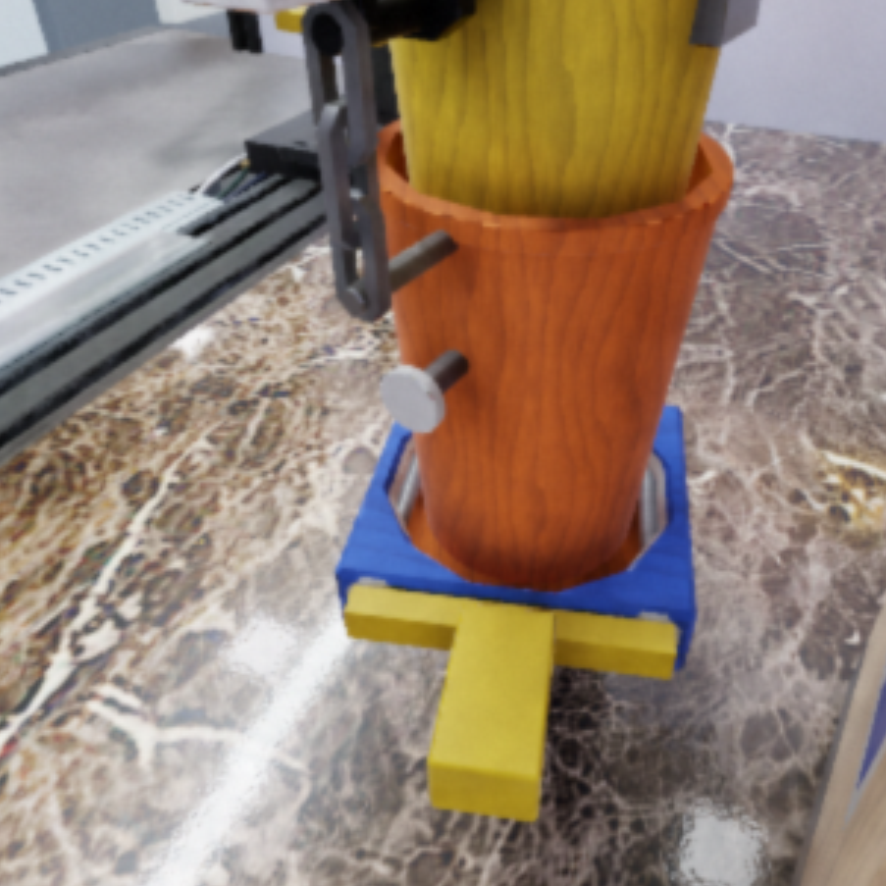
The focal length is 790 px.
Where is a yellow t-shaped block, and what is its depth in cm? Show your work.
Location: (463, 766)
Opposite edges: (488, 814), (514, 603)
Size in pixels = √((514 - 488)² + (814 - 603)²) = 213 px
Physical size ≈ 3.5 cm
Depth = focal length · physical size / size in pixels = 790 · 3.5 / 213 = 13.0 cm
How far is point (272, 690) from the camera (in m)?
0.236
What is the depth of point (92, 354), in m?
0.380
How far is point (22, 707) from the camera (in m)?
0.230
